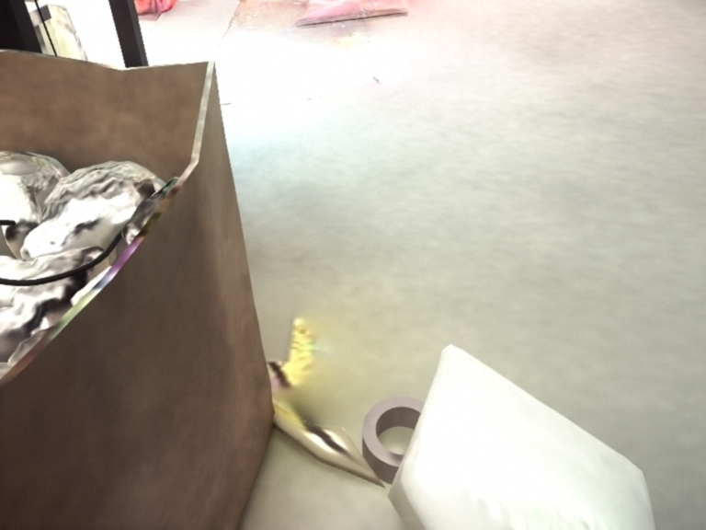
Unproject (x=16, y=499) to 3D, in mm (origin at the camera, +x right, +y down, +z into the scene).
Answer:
(-177, 123, 314)

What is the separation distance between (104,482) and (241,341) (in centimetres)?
28.4

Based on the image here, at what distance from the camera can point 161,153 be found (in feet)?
2.053

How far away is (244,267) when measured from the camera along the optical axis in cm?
66.2

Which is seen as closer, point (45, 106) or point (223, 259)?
point (223, 259)

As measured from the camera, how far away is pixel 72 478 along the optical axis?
356 mm

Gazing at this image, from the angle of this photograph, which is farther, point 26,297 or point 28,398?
point 26,297

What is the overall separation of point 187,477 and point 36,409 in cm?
25.9

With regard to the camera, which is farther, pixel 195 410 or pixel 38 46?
pixel 38 46

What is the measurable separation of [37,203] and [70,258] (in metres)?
0.114

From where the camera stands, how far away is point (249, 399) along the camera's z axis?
2.389ft

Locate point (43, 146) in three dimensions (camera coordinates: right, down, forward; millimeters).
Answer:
(-341, -130, 661)

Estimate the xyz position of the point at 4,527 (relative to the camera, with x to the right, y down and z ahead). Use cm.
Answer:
(-18.1, 13.6, 31.1)

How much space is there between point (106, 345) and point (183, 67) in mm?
295

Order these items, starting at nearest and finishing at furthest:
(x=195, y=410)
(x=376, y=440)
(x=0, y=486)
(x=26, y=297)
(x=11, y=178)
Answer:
(x=0, y=486)
(x=26, y=297)
(x=195, y=410)
(x=11, y=178)
(x=376, y=440)

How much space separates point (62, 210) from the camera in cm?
55.6

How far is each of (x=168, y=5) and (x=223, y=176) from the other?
1.963m

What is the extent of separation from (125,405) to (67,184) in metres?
0.286

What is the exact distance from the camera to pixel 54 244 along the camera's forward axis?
533 millimetres

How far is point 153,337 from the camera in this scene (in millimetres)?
415

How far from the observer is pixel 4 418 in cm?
29.0

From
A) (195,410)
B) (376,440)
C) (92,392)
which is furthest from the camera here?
(376,440)

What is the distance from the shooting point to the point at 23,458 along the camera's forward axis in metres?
0.311
